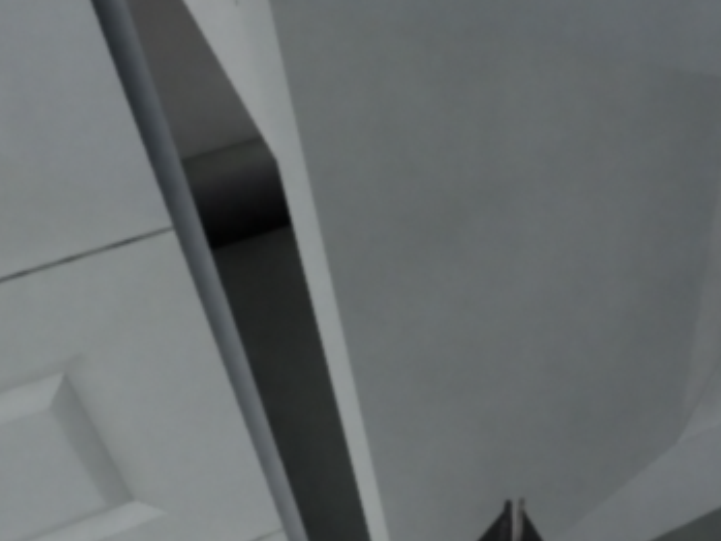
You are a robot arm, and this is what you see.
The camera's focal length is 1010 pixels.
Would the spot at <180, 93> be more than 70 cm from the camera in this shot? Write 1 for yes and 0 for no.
1
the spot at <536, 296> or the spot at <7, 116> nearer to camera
the spot at <536, 296>
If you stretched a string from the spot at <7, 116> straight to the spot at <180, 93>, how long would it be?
78.9 cm
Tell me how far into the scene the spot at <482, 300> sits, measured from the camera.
13.5 cm
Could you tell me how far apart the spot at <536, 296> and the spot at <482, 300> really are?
0.9 cm
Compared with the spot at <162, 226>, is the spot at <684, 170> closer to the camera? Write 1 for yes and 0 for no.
1
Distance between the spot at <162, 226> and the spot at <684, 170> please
32.0 cm
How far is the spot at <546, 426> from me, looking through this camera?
15.9 cm
